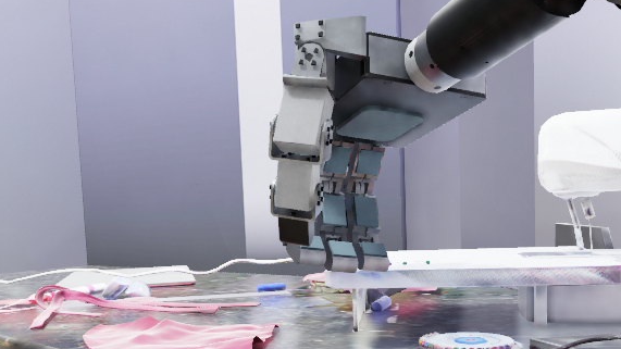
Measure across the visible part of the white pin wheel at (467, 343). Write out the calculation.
Physical size: about 7.7 cm
Edge pixels: (419, 343), (514, 343)
Apparent size = 514 - 419 = 95 px
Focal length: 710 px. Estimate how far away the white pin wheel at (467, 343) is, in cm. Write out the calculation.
Distance = focal length * physical size / apparent size = 710 * 7.7 / 95 = 57.5 cm
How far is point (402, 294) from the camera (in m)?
0.985
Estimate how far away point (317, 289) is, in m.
1.054
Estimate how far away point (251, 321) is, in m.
0.816
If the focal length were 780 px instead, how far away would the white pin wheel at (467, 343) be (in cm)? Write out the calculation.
Distance = focal length * physical size / apparent size = 780 * 7.7 / 95 = 63.2 cm
